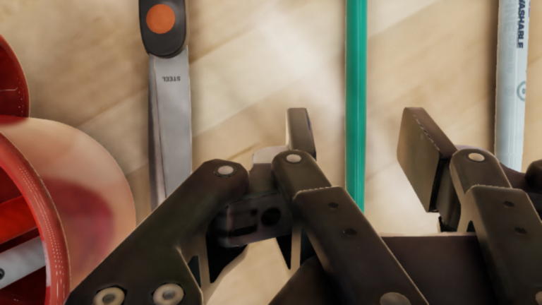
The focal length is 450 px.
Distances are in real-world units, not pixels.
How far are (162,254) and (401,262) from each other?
0.155 ft

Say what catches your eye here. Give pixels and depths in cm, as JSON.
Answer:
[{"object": "marker", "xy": [517, 18], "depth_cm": 16.9}, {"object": "thin green pen", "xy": [356, 8], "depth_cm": 17.2}]

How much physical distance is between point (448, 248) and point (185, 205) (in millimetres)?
57

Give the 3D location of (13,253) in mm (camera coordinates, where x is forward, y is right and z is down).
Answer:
(144, -82, 32)

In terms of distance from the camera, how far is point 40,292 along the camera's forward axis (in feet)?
0.592

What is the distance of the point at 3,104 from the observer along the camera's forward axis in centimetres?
16.2

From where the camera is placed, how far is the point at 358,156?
0.174 m

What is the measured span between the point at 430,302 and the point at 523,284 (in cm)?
1.5

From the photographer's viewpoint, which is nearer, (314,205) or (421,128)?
(314,205)

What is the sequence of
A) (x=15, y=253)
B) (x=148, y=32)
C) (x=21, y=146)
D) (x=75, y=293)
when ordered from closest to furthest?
(x=75, y=293), (x=21, y=146), (x=15, y=253), (x=148, y=32)

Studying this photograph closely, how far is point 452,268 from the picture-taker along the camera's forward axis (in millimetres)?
88

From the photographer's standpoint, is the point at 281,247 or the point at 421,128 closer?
the point at 281,247

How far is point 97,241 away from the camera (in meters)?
0.138

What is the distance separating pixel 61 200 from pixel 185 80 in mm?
69

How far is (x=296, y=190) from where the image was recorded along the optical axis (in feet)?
0.352

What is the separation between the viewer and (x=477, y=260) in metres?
0.090

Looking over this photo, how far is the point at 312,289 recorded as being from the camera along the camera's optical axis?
0.274ft

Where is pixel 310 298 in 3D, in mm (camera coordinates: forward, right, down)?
(82, 7, 26)
